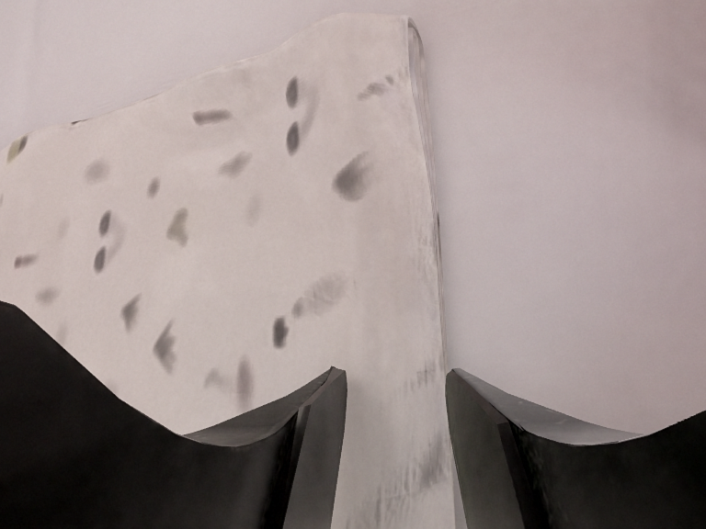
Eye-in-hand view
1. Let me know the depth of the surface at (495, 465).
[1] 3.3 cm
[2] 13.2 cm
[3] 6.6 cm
[3] 6.6 cm
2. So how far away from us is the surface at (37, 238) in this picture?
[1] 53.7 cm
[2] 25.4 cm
[2] 25.4 cm
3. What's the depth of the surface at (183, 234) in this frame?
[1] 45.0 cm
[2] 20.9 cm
[2] 20.9 cm
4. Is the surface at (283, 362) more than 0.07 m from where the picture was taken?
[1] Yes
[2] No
[1] Yes
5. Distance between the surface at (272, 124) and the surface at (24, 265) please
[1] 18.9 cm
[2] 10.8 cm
[1] 18.9 cm
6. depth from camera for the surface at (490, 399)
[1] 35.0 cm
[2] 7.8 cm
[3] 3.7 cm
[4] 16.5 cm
[2] 7.8 cm
